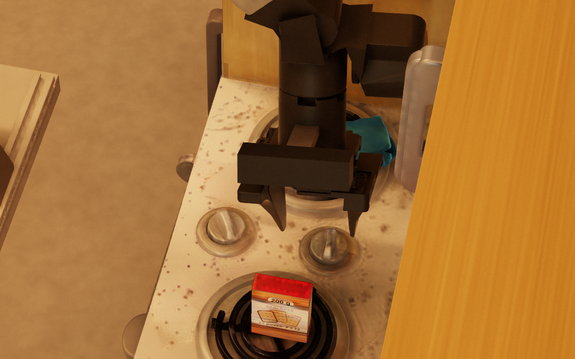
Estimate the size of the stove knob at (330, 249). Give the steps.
Real size ≈ 3.5 cm
Opposite edges: (315, 234), (341, 260)
Apparent size = sqrt((341 - 315)^2 + (260 - 234)^2) = 37 px
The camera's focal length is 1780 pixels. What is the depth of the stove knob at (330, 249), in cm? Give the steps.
Depth = focal length * real size / apparent size = 1780 * 3.5 / 37 = 168.4 cm
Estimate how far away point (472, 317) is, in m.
1.042
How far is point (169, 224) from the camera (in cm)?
236.5
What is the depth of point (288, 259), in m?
1.606
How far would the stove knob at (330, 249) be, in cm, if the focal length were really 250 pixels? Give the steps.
Depth = focal length * real size / apparent size = 250 * 3.5 / 37 = 23.6 cm
